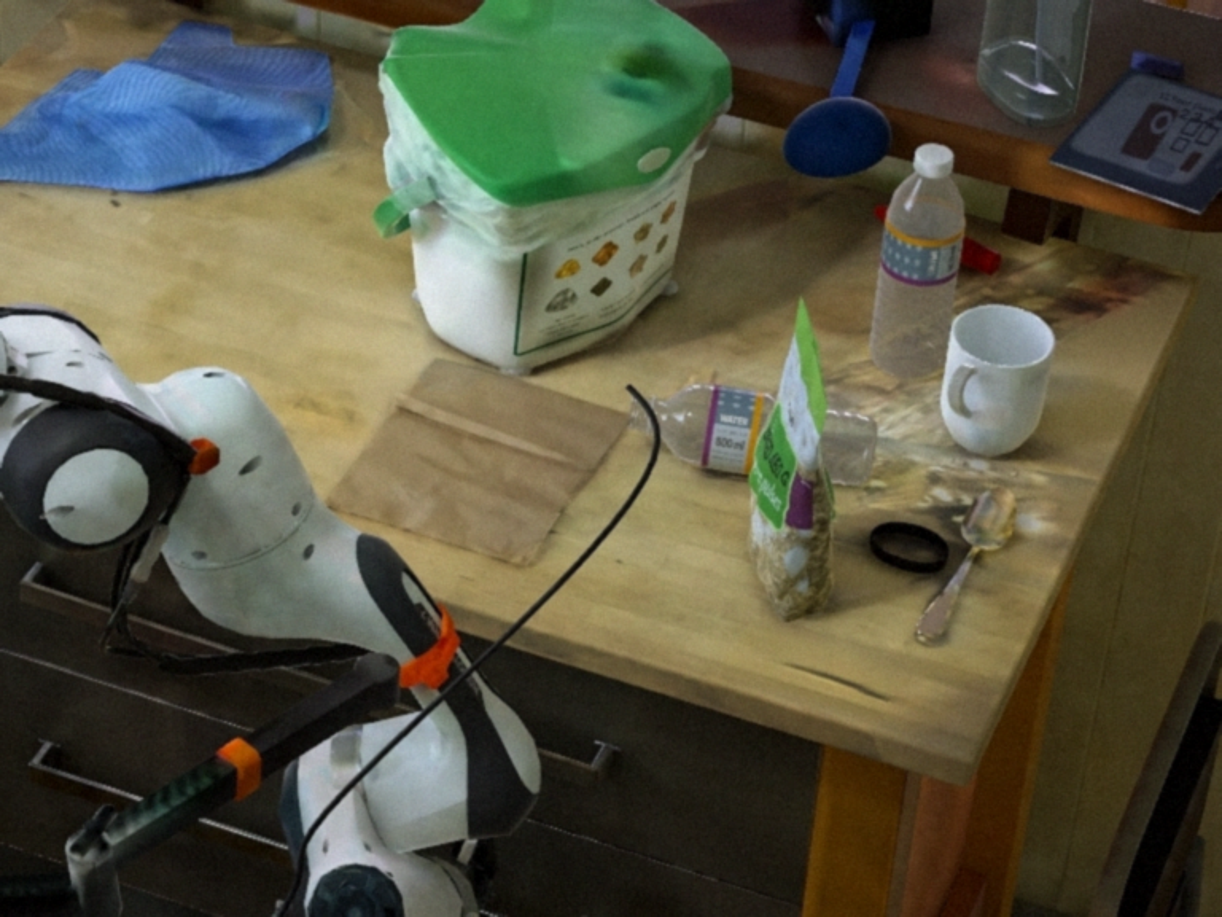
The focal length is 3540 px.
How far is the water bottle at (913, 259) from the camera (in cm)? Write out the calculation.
Physical span ≈ 6.3 cm
Opposite edges: (880, 255), (959, 266)
Apparent span = √((959 − 880)² + (266 − 255)²) = 80 px
Distance from the camera = focal length × physical span / apparent span = 3540 × 6.3 / 80 = 278.8 cm
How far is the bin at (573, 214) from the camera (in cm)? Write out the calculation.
Physical span ≈ 24.8 cm
Opposite edges: (390, 187), (688, 187)
Apparent span = 688 − 390 = 298 px
Distance from the camera = focal length × physical span / apparent span = 3540 × 24.8 / 298 = 294.6 cm
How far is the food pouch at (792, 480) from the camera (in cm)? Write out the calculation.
Physical span ≈ 22.2 cm
Opposite edges: (789, 622), (796, 320)
Apparent span = √((796 − 789)² + (622 − 320)²) = 302 px
Distance from the camera = focal length × physical span / apparent span = 3540 × 22.2 / 302 = 260.2 cm
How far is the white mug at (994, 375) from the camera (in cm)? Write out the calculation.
Physical span ≈ 11.7 cm
Opposite edges: (979, 453), (1009, 305)
Apparent span = √((1009 − 979)² + (453 − 305)²) = 151 px
Distance from the camera = focal length × physical span / apparent span = 3540 × 11.7 / 151 = 274.3 cm
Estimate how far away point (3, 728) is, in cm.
291.7
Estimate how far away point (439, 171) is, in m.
2.707
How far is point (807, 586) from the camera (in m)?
2.584
